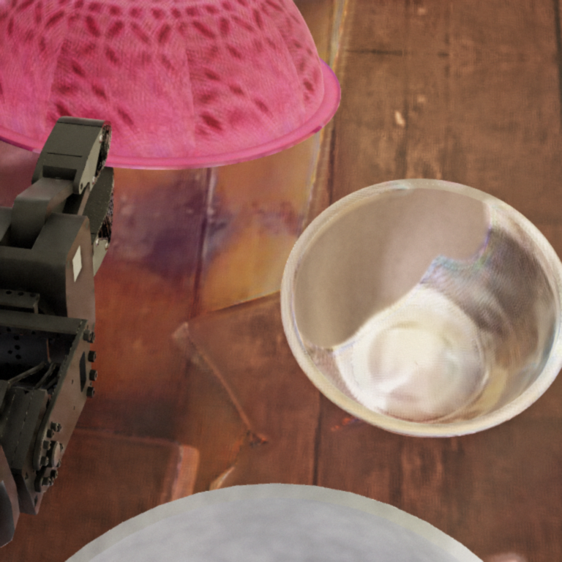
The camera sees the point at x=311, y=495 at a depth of 63.6 centimeters.
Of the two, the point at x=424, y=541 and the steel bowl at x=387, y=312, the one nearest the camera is the point at x=424, y=541.
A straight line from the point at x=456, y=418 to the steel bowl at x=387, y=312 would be 9.2 centimeters long.
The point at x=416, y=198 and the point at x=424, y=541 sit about 26.1 centimeters from each other.
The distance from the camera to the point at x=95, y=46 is 76.8 centimeters.
